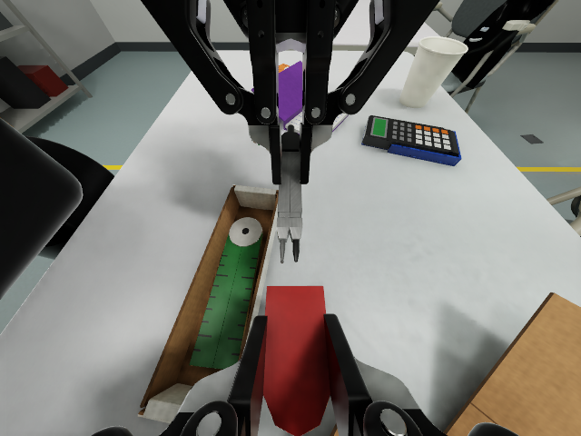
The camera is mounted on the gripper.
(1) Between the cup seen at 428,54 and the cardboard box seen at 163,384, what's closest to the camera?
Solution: The cardboard box.
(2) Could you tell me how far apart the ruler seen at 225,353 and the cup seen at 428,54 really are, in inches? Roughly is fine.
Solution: 19in.
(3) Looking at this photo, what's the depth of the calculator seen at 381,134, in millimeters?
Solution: 279mm.
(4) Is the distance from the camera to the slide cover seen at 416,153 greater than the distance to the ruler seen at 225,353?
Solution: Yes.
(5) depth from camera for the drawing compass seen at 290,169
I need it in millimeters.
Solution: 133mm.
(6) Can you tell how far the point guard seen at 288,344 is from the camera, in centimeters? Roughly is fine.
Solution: 7cm.
